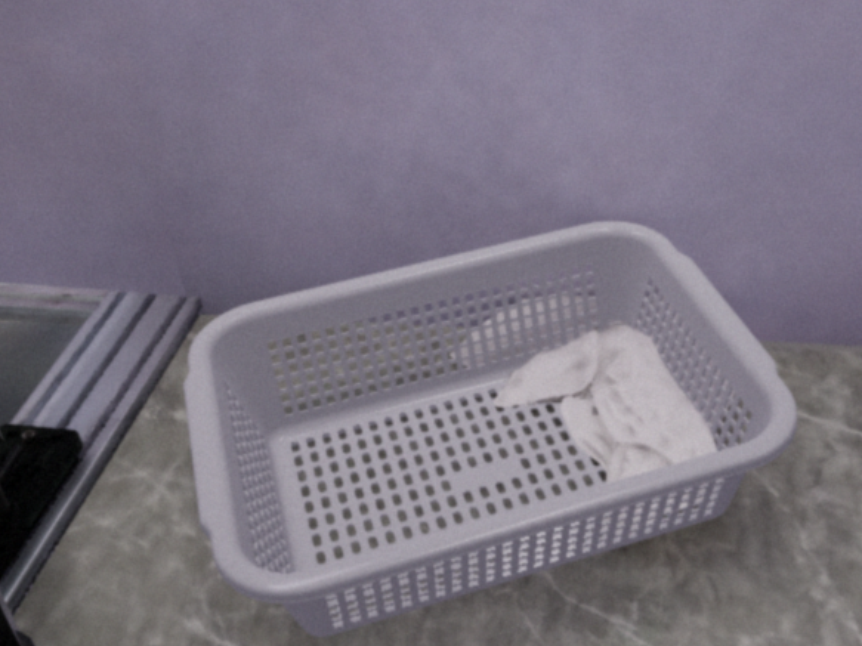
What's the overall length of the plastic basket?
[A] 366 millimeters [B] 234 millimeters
A
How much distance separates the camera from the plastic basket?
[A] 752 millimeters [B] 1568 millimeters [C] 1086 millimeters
A
